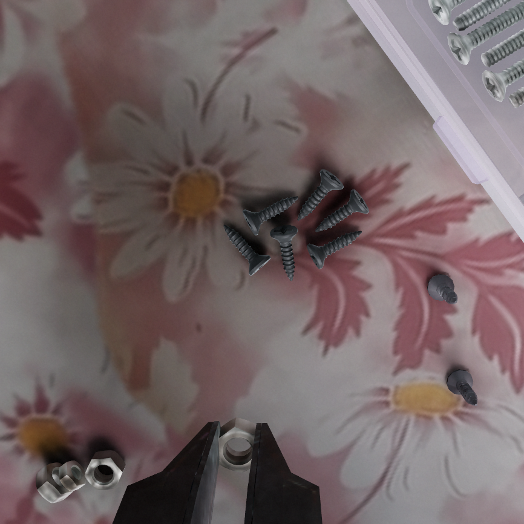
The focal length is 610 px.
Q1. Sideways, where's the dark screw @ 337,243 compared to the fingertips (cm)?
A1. It comes to 2.6 cm to the right.

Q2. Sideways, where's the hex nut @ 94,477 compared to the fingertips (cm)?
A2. It comes to 4.8 cm to the left.

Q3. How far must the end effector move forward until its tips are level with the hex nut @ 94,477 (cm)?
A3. About 3.6 cm.

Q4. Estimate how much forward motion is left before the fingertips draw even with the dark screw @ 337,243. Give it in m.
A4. 0.042 m forward.

